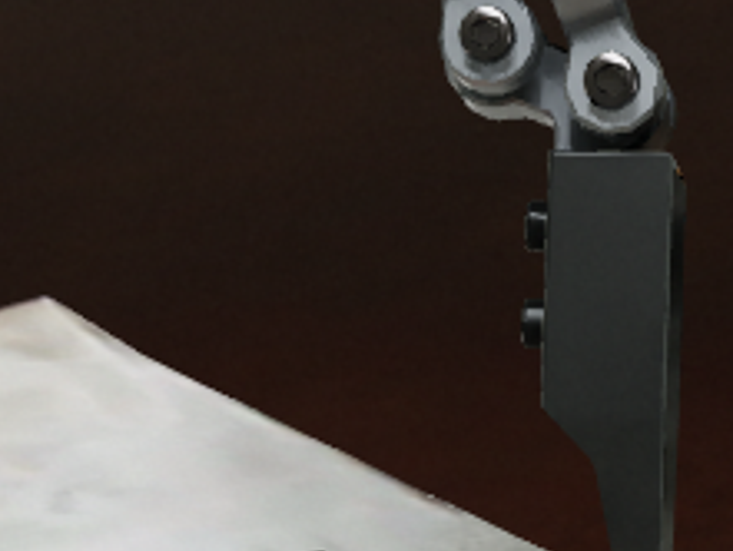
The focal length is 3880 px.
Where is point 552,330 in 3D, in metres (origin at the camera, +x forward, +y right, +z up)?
(0.384, 0.018, -0.005)

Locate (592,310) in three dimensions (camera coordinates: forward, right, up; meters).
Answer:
(0.384, 0.022, -0.003)

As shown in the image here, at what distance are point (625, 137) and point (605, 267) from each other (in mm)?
14

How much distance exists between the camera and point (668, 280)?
1.257 ft

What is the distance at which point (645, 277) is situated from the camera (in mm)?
384

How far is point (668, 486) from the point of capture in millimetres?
390

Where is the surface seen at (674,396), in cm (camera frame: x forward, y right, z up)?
(39.6, 3.1, -1.2)

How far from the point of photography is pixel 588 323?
384 mm

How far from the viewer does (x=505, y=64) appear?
0.386 m

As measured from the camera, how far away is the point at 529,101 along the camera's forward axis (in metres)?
0.392

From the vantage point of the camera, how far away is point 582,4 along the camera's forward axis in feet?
1.251

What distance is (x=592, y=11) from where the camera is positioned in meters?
0.383

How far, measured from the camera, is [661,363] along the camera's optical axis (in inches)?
15.06
